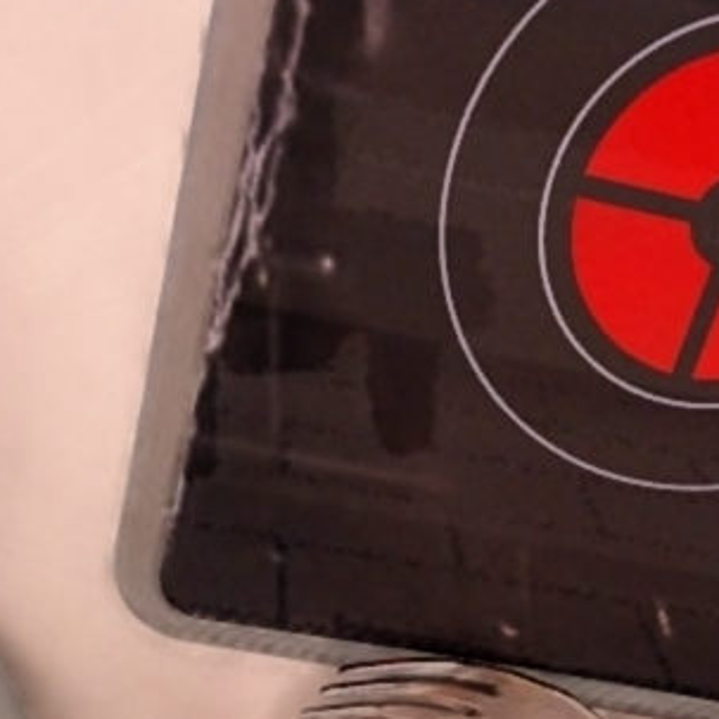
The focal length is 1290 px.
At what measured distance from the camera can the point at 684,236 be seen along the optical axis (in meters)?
0.198

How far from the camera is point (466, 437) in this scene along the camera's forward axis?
0.684 feet

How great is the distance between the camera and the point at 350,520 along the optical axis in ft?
0.699

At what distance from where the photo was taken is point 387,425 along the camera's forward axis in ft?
0.679

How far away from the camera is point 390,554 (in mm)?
216

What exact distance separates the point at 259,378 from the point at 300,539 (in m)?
0.030

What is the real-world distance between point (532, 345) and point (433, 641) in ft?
0.187

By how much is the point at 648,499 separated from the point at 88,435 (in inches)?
3.66

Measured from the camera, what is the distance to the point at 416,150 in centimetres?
19.1

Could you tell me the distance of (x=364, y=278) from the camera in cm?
19.7

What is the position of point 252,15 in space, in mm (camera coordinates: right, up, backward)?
(-15, 47, -182)

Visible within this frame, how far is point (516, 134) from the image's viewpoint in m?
0.190

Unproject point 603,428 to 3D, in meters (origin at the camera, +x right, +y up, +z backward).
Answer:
(0.040, -0.011, -0.209)

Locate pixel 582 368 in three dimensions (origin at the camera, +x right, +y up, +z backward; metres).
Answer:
(0.035, -0.002, -0.205)

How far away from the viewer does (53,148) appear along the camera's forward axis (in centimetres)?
19.1
